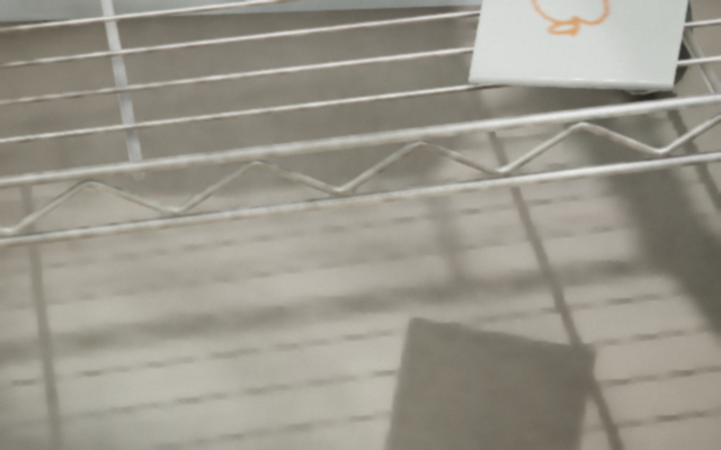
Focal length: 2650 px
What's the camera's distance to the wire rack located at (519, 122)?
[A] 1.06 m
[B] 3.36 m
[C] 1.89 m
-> A
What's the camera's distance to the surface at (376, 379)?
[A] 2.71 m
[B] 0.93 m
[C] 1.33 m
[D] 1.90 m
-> C
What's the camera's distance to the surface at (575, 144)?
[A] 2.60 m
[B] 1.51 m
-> B
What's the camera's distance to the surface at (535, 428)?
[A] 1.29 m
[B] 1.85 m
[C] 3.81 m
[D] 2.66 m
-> A
